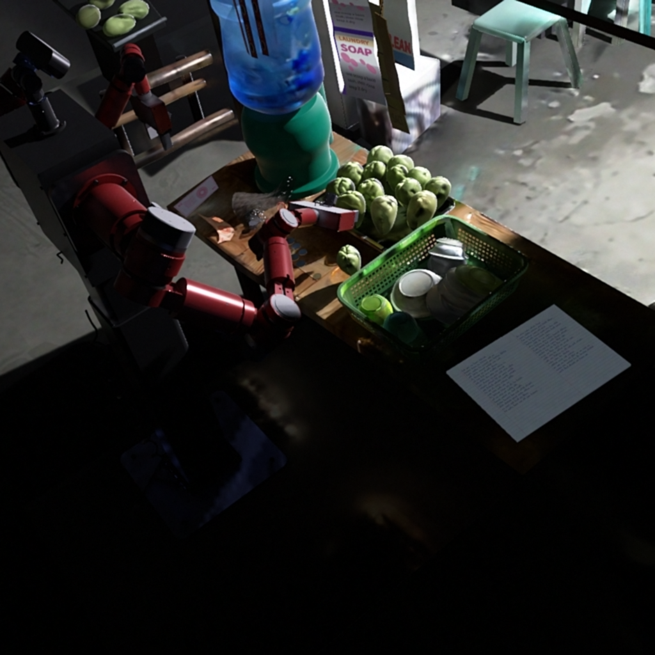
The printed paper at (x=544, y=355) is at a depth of 1.81 m.
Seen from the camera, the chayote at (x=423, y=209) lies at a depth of 2.07 m.
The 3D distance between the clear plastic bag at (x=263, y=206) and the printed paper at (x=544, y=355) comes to 0.92 m.
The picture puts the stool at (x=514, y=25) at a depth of 3.51 m.
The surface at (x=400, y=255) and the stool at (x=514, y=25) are 1.98 m apart.
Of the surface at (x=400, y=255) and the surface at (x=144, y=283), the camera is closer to the surface at (x=144, y=283).
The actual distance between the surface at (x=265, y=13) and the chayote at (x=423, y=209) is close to 0.62 m.
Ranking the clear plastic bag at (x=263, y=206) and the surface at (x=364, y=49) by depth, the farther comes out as the clear plastic bag at (x=263, y=206).
